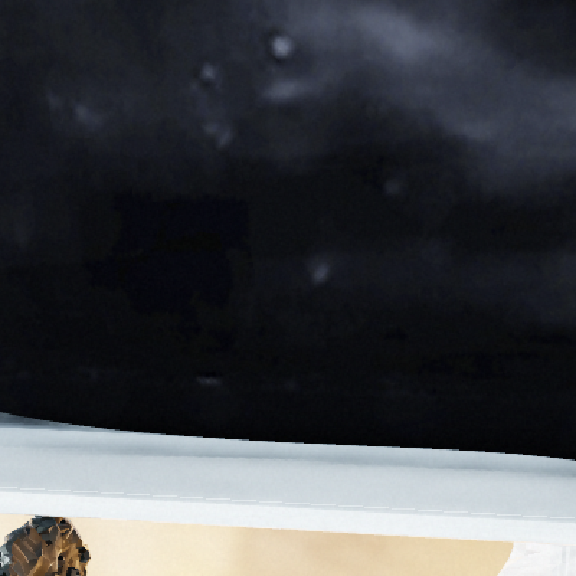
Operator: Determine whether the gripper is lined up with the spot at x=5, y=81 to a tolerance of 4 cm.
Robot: No.
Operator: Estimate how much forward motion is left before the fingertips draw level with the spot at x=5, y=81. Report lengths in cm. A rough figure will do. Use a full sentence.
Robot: The remaining forward travel before the fingers are even with the spot at x=5, y=81 is 4 cm.
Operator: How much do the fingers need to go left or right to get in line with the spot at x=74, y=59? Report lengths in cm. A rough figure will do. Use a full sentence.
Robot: The off-center distance of the spot at x=74, y=59 from the gripper centerline is 4 cm left.
